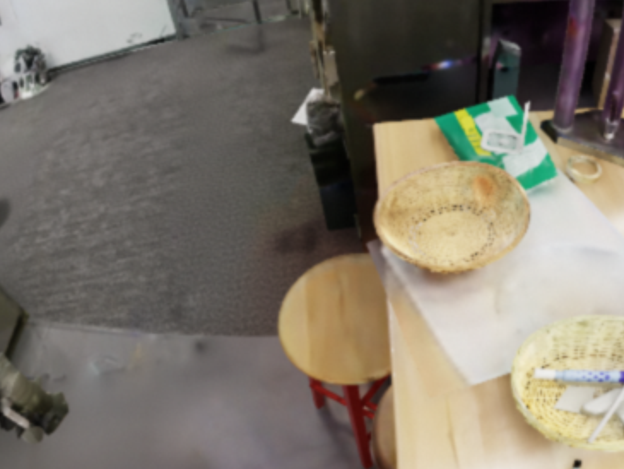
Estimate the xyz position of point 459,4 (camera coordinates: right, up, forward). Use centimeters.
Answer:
(40.1, 63.0, 106.7)

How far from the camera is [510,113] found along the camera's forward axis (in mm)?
751

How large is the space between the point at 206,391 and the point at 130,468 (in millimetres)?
414

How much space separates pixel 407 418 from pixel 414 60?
1035 millimetres

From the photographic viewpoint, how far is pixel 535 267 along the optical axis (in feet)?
1.909

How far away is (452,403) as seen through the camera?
1.602 feet

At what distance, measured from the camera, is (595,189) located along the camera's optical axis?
25.72 inches

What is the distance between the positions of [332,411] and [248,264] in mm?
754

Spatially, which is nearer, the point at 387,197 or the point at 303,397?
the point at 387,197

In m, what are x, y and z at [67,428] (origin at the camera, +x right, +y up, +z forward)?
(-0.971, -0.789, 1.490)

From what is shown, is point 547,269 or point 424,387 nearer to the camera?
point 424,387

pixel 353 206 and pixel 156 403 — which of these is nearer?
pixel 156 403

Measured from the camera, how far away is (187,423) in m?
1.469

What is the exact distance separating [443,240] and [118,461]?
1.432 m

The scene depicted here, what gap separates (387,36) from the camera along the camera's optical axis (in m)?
1.150

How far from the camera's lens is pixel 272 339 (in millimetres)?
1652

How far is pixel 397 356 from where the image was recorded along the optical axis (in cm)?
54.4
